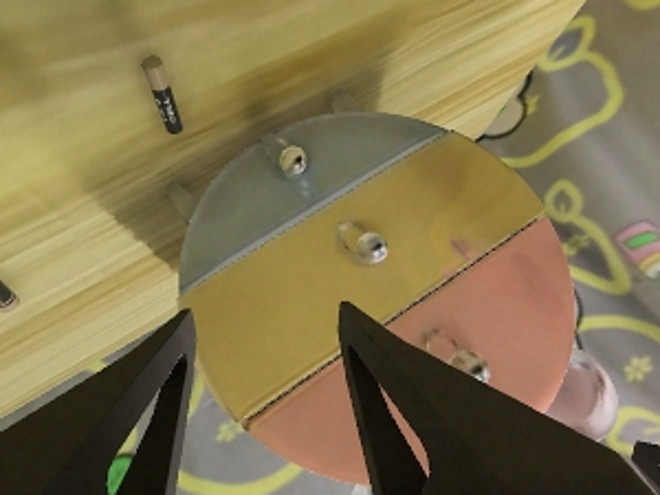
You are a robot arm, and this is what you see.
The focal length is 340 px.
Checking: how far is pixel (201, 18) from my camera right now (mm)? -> ~158 mm
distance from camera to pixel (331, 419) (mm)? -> ~175 mm
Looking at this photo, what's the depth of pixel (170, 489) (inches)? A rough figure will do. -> ~3 in
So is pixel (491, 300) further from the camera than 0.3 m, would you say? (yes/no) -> no
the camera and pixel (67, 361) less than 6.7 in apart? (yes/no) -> no
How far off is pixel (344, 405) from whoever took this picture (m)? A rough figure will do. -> ~0.18 m
